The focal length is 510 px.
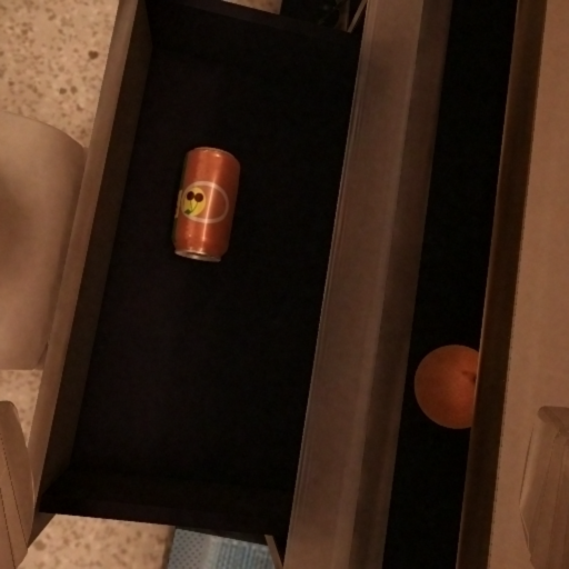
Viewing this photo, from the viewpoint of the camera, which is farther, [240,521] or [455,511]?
[240,521]

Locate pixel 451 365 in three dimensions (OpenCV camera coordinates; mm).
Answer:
(114, 55, 346)

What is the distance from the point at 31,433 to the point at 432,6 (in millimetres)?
468

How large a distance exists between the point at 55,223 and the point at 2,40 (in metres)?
0.483

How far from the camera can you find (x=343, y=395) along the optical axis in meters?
0.312

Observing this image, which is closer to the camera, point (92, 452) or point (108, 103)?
point (108, 103)

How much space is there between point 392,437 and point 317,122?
491mm

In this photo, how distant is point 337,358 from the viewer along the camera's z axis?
341mm

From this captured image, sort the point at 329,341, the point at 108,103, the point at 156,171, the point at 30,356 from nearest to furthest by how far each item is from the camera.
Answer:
the point at 329,341 → the point at 108,103 → the point at 156,171 → the point at 30,356

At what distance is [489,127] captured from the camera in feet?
1.384

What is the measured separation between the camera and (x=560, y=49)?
0.535 ft

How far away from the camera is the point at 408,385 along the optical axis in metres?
0.391

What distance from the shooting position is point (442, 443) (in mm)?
391

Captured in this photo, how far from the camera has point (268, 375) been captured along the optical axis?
622 mm

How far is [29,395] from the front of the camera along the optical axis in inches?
35.77

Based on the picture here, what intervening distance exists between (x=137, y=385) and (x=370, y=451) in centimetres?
40.0

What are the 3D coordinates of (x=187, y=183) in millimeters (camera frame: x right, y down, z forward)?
(-109, -113, 570)
